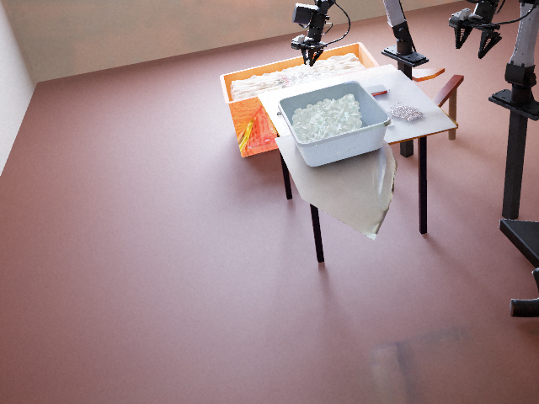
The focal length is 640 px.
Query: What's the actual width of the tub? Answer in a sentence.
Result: It's about 31 cm across.
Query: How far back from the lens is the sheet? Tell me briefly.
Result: Maybe 189 cm.
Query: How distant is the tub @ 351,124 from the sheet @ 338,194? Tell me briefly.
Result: Best guess: 29 cm.
